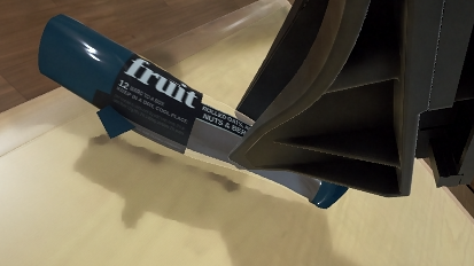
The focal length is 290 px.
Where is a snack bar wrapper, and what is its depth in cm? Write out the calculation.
Location: (157, 103)
Edge pixels: (39, 47), (320, 208)
Apparent span = √((320 - 39)² + (208 - 47)²) = 324 px
True span ≈ 15.3 cm
Distance = focal length × true span / apparent span = 290 × 15.3 / 324 = 13.7 cm
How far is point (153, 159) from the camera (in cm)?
18.2
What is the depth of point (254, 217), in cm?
20.7
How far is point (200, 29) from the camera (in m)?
0.257
